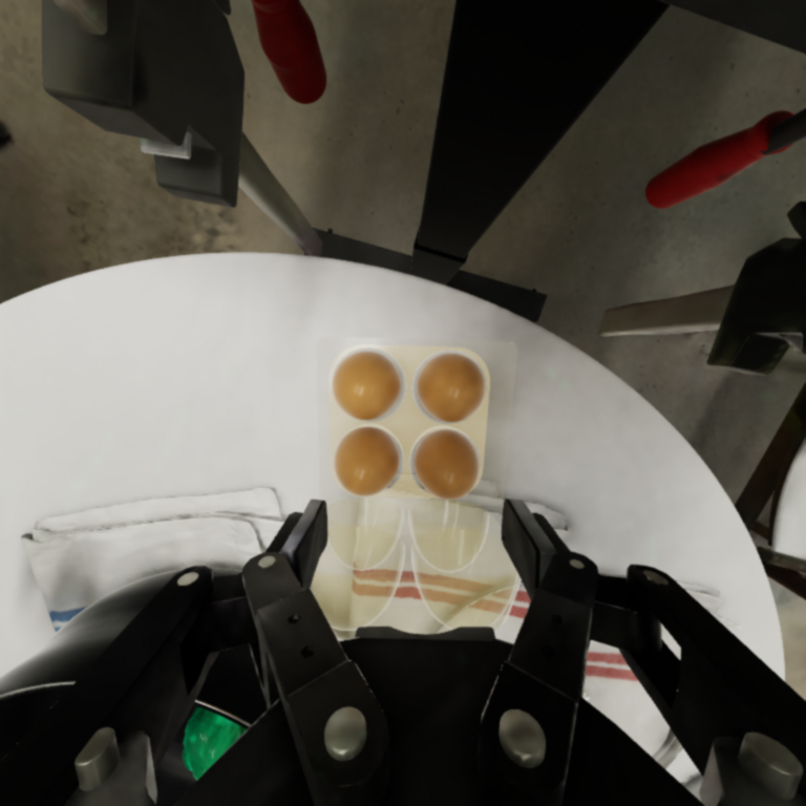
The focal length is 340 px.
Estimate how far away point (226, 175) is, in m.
0.11
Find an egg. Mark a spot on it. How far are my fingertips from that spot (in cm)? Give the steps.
Where the fingertips would meet: at (414, 507), depth ≈ 15.2 cm
Egg: at (364, 470), depth ≈ 19.0 cm
Forward = object depth - fingertip depth = 19.0 - 15.2 = 3.8 cm
Right of the fingertips ≈ -2.7 cm
Down from the fingertips ≈ -0.8 cm
Distance = √(forward² + right² + down²) = √(3.8² + (-2.7)² + (-0.8)²) = 4.7 cm
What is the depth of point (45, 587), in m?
0.27
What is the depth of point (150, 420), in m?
0.25
